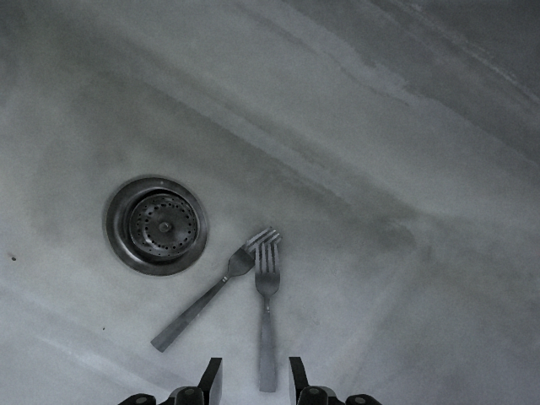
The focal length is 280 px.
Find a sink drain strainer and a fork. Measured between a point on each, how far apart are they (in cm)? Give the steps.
Sink drain strainer: pixel (171, 231), depth: about 34.5 cm
Fork: pixel (267, 380), depth: about 32.3 cm
Difference in the image plane: about 20.8 cm
Depth difference = 34.5 - 32.3 = 2.2 cm
Distance = sqrt(difference in the image plane^2 + depth difference^2) = sqrt(20.8^2 + 2.2^2) = 20.9 cm
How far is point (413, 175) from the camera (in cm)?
18.8
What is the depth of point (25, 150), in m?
0.293
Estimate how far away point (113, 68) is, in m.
0.277
